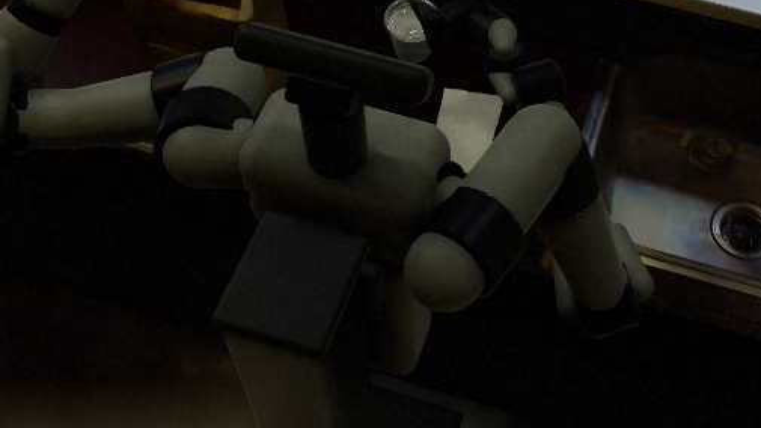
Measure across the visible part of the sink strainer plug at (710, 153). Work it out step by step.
Actual size ≈ 7.8 cm
Endpoints: (687, 147), (732, 159)
Apparent size = √((732 − 687)² + (159 − 147)²) = 47 px
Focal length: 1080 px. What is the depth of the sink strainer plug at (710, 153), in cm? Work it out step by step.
Distance = focal length × actual size ÷ apparent size = 1080 × 7.8 ÷ 47 = 179.2 cm
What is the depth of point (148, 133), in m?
1.19
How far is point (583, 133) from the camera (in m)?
1.65
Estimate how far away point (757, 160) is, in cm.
185.0
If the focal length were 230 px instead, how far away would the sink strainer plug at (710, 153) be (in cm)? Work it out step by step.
Distance = focal length × actual size ÷ apparent size = 230 × 7.8 ÷ 47 = 38.2 cm
